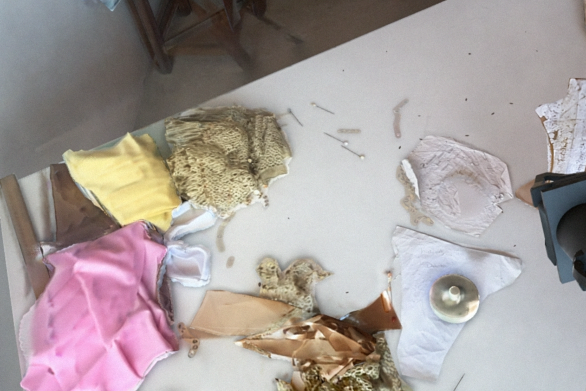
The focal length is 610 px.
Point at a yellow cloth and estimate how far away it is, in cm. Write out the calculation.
Location: (130, 174)
Endpoints: (94, 204), (167, 168)
Size in pixels = sqrt((167 - 94)^2 + (204 - 168)^2) = 81 px
Real size ≈ 13.7 cm
Depth = focal length * real size / size in pixels = 610 * 13.7 / 81 = 103.2 cm
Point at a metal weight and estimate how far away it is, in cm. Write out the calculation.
Location: (455, 307)
Endpoints: (429, 298), (479, 298)
Size in pixels = 479 - 429 = 50 px
Real size ≈ 6.8 cm
Depth = focal length * real size / size in pixels = 610 * 6.8 / 50 = 83.0 cm
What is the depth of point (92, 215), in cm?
102.1
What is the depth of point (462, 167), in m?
1.014
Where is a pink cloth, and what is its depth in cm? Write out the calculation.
Location: (90, 319)
Endpoints: (29, 310), (162, 305)
Size in pixels = sqrt((162 - 29)^2 + (310 - 305)^2) = 133 px
Real size ≈ 20.1 cm
Depth = focal length * real size / size in pixels = 610 * 20.1 / 133 = 92.2 cm
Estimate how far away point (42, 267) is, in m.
0.967
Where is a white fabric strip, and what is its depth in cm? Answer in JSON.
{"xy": [182, 264], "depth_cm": 94.3}
